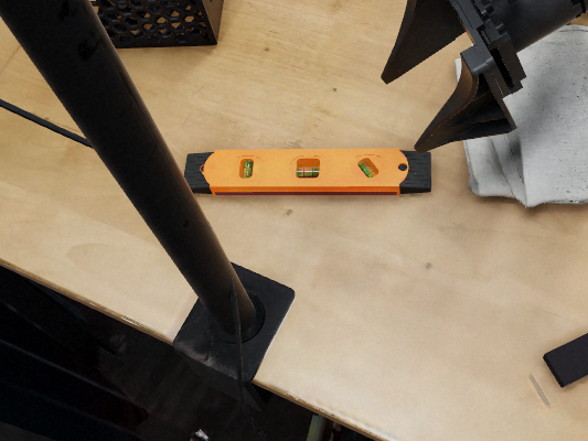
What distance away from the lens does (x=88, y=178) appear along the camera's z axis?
0.715 m

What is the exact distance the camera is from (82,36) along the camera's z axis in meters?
0.299

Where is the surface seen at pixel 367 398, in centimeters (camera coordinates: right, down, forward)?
(6.0, 14.5, 57.8)

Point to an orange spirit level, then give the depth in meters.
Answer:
[277,173], 0.665 meters

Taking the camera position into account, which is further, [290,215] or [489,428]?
[290,215]

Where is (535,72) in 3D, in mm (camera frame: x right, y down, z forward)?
(234, -144, 683)

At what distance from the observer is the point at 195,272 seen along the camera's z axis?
495mm

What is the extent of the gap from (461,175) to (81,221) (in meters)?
0.364

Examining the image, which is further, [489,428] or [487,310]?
[487,310]

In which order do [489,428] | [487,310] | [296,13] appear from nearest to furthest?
1. [489,428]
2. [487,310]
3. [296,13]

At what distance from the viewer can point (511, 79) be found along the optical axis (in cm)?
54.9

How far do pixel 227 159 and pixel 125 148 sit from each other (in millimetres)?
320

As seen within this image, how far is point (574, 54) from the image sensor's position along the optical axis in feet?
2.247

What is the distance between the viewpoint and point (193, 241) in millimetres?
460

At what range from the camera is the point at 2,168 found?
73.5 cm

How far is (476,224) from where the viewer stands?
2.077ft

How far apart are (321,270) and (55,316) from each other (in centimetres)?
82.5

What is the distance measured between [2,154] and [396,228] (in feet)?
1.348
